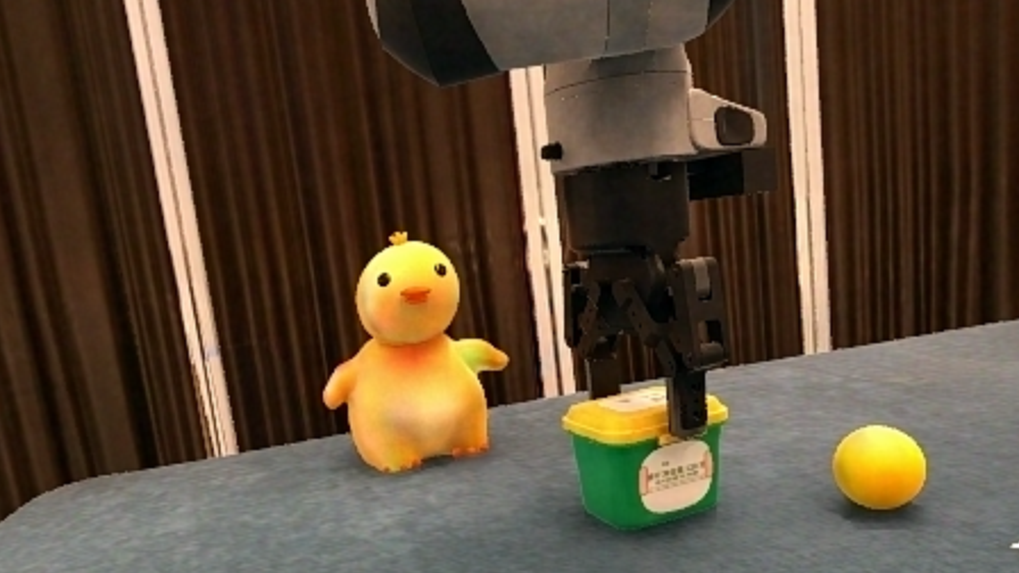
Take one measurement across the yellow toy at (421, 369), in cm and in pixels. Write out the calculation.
True span ≈ 18.3 cm
Opposite edges: (390, 470), (454, 268)
Apparent span = √((454 - 390)² + (470 - 268)²) = 212 px
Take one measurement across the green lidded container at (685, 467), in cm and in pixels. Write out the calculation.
True span ≈ 8.7 cm
Opposite edges: (580, 481), (718, 471)
Apparent span = √((718 - 580)² + (481 - 471)²) = 138 px
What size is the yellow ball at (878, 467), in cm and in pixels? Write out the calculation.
True span ≈ 4.9 cm
Opposite edges: (849, 497), (909, 437)
Apparent span = √((909 - 849)² + (497 - 437)²) = 85 px
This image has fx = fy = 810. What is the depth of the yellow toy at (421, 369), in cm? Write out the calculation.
Distance = focal length × true span / apparent span = 810 × 18.3 / 212 = 69.9 cm
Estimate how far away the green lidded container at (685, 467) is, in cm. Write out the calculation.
Distance = focal length × true span / apparent span = 810 × 8.7 / 138 = 51.1 cm
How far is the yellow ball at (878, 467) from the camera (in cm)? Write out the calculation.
Distance = focal length × true span / apparent span = 810 × 4.9 / 85 = 46.7 cm
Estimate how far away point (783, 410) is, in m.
0.75
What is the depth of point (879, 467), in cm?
47.1
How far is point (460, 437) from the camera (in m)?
0.72
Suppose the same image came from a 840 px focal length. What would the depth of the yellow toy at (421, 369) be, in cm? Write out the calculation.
Distance = focal length × true span / apparent span = 840 × 18.3 / 212 = 72.5 cm
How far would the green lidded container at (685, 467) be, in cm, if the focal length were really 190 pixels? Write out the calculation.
Distance = focal length × true span / apparent span = 190 × 8.7 / 138 = 12.0 cm
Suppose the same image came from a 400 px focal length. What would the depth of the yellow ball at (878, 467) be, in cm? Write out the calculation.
Distance = focal length × true span / apparent span = 400 × 4.9 / 85 = 23.1 cm
